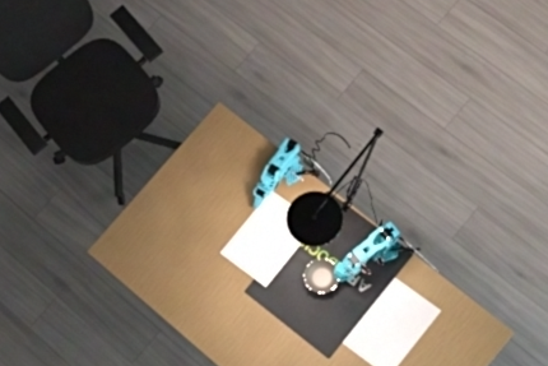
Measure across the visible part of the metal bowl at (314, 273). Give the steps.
True span ≈ 12.1 cm
Edge pixels: (321, 258), (321, 293)
Apparent span = 293 − 258 = 35 px
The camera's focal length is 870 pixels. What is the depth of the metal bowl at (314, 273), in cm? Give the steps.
Distance = focal length × true span / apparent span = 870 × 12.1 / 35 = 300.8 cm
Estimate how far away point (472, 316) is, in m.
3.009
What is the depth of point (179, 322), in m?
3.111
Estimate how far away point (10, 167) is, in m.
4.104
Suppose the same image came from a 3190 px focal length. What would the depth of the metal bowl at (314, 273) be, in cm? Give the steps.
Distance = focal length × true span / apparent span = 3190 × 12.1 / 35 = 1102.8 cm
